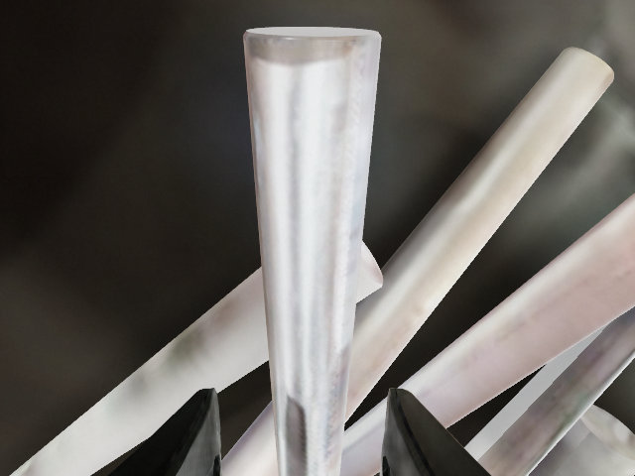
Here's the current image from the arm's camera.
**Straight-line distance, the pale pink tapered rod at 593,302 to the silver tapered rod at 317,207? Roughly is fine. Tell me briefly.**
8 cm or so.

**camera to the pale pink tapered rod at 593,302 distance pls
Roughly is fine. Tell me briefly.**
Roughly 12 cm.

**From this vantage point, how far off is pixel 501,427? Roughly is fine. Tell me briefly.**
Somewhere near 15 cm.

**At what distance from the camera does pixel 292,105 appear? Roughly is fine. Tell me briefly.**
8 cm.

